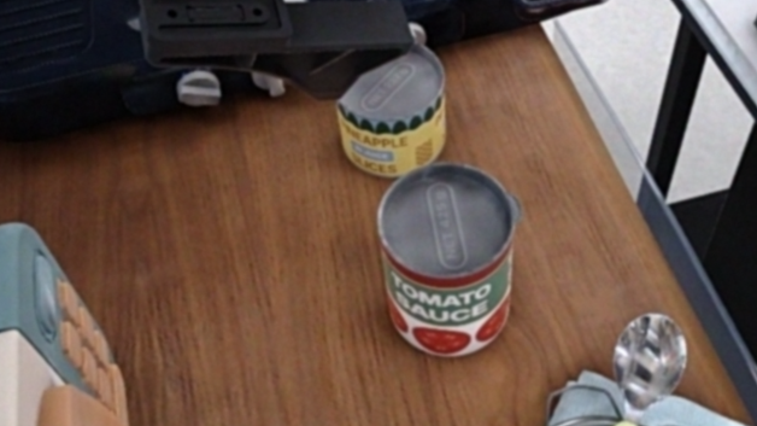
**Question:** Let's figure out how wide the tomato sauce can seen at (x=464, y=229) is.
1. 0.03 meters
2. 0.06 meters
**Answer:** 2

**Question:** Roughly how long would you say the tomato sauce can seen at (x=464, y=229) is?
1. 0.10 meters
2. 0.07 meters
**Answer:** 1

